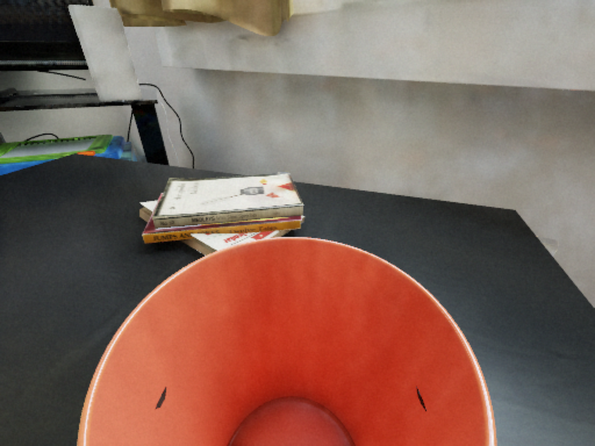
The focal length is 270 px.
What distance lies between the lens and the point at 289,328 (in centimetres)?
10.7

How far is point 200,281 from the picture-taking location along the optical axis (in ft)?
0.267

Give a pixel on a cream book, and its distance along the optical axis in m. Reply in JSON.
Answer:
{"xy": [258, 191], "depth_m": 0.373}

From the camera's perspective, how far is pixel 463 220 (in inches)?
15.37

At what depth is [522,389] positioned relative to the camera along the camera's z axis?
190 mm

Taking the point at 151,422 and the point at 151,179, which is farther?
the point at 151,179

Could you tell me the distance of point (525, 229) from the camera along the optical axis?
1.216ft

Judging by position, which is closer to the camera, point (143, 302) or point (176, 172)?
point (143, 302)

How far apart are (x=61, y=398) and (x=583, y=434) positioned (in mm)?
336

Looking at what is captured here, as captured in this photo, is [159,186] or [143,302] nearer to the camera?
[143,302]

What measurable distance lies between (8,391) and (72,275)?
12.1cm

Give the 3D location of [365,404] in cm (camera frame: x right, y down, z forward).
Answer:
(2.5, 6.7, 9.9)

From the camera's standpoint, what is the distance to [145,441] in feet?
0.200

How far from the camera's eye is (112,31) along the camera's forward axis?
0.663 m

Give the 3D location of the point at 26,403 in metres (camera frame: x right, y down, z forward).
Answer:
(-0.179, 0.119, 0.179)

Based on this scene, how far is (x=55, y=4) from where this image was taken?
70.3 cm

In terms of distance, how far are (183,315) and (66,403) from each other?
7.16 inches

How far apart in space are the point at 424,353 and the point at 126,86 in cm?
90.8
